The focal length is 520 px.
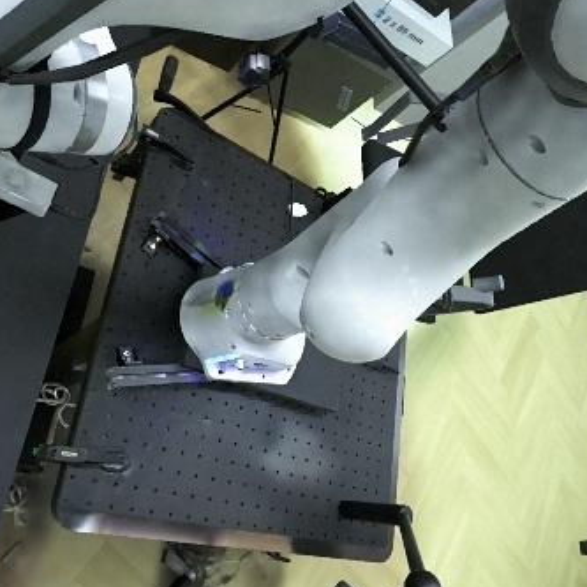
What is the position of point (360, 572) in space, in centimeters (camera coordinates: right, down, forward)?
(24.5, 102.6, 181.7)

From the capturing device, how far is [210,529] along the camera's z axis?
0.76m

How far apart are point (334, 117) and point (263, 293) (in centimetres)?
175.0

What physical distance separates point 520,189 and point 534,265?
142.1cm

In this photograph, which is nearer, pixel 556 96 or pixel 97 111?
pixel 556 96

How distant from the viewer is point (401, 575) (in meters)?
1.93

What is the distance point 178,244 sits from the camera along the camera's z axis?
2.653 ft

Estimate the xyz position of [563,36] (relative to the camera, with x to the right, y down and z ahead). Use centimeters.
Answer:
(11.4, -10.8, 23.9)

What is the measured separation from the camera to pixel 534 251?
167.9 centimetres

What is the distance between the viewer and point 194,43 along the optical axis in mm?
1896

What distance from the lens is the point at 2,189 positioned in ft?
1.56

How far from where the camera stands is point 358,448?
38.28 inches

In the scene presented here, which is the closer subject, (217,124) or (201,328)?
(201,328)

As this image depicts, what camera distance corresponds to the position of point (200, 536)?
744mm

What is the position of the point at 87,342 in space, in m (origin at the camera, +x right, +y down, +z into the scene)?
(-0.424, 0.103, 1.032)

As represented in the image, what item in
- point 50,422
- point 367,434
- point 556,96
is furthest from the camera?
point 50,422

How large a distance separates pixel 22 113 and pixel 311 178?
6.125ft

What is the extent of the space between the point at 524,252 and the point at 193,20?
1.60 metres

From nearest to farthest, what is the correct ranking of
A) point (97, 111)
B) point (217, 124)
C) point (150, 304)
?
point (97, 111)
point (150, 304)
point (217, 124)

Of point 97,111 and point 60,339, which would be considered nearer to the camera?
point 97,111

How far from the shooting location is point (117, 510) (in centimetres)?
67.2

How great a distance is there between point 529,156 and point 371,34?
409mm

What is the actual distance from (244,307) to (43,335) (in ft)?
0.91
